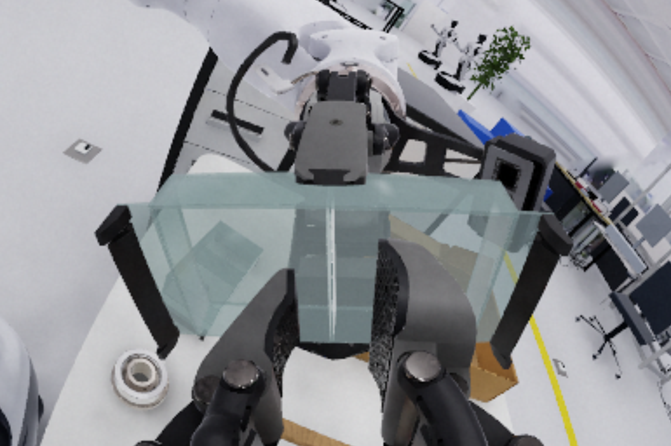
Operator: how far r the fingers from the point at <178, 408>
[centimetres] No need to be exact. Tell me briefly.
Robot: approx 26 centimeters
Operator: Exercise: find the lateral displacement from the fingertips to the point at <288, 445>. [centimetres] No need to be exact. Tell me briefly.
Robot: Approximately 7 centimeters to the left.
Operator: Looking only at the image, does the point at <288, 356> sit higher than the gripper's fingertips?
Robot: No.
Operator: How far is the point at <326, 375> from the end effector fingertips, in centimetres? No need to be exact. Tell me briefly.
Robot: About 32 centimeters straight-line.
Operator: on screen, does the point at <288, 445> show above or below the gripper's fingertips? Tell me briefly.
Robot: The point at <288, 445> appears below the gripper's fingertips in the frame.
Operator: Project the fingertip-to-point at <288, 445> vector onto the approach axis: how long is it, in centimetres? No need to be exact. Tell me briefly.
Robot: The point at <288, 445> is 4 centimeters ahead.
